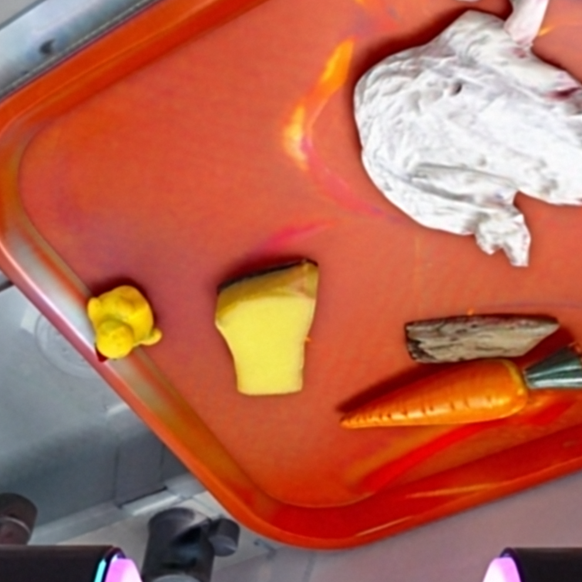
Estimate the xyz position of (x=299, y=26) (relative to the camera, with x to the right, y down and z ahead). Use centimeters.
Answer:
(0.3, -9.9, 29.6)

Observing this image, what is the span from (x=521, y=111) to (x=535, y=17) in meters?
0.040

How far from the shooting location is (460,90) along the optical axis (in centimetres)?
28.7

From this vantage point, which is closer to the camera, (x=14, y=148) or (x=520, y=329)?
(x=14, y=148)

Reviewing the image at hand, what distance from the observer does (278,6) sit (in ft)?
0.959

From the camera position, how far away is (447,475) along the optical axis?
429 mm

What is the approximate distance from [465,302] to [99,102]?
0.602ft

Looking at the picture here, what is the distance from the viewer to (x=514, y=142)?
0.295 meters

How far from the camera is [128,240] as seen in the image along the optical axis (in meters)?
0.353

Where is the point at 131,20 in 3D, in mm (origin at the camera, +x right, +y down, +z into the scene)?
(-57, -97, 284)

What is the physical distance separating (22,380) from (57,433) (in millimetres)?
47

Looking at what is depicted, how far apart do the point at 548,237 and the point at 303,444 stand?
170 mm

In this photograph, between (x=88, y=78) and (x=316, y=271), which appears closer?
(x=88, y=78)

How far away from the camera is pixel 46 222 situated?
349 mm

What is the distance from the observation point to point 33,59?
31.6cm

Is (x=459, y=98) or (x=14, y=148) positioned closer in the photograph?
(x=459, y=98)

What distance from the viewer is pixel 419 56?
28.5 centimetres
